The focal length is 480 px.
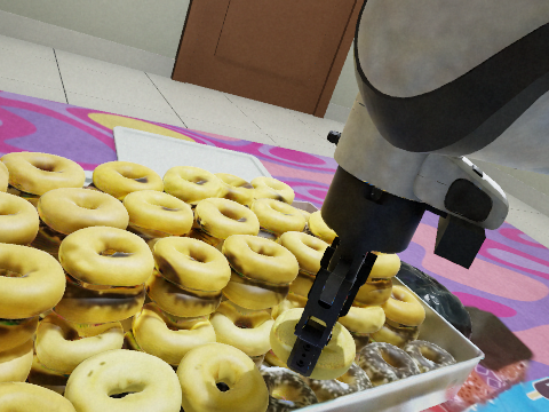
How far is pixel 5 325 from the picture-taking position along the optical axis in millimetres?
347

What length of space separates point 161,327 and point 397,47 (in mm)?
321

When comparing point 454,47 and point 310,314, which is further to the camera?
point 310,314

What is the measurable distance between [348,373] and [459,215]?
24.7 cm

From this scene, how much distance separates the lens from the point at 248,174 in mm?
1536

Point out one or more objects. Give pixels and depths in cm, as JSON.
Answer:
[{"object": "donut", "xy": [117, 268], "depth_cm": 39.7}]

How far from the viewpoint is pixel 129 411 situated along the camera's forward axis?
0.337 m

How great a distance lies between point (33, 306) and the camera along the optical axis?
33.9cm

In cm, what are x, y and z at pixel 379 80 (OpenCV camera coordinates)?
(4.5, -5.3, 20.5)

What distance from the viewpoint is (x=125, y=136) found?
1472 millimetres

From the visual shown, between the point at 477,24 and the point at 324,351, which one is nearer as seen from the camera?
the point at 477,24

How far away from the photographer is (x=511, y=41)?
0.546 ft

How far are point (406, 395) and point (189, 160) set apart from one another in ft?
3.595

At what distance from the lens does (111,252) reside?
0.436m

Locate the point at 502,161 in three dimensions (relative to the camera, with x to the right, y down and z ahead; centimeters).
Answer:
(11.6, -2.2, 24.0)

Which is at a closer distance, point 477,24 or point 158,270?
point 477,24

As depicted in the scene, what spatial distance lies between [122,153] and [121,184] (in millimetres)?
816

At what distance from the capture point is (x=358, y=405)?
0.451 m
